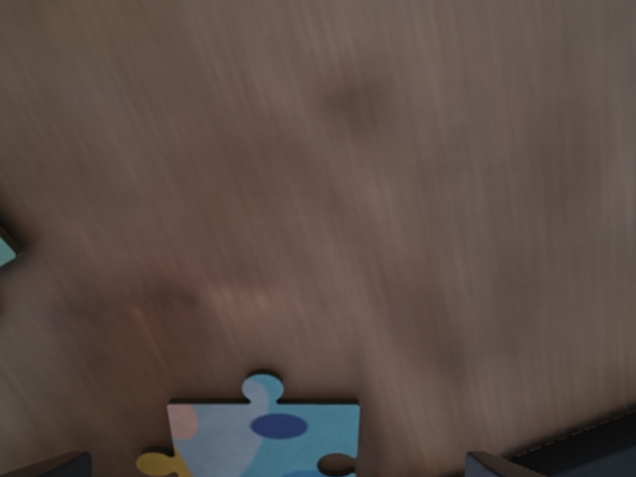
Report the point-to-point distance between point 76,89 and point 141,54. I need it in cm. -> From point 76,89 to point 141,54 it is 1.7 cm.
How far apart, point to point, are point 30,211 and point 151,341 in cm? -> As the crow flies, point 30,211 to point 151,341 is 4.7 cm.
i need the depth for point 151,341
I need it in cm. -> Point 151,341 lies at roughly 12.0 cm from the camera.
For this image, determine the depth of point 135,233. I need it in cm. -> The distance between the camera and point 135,233 comes out to 10.7 cm.
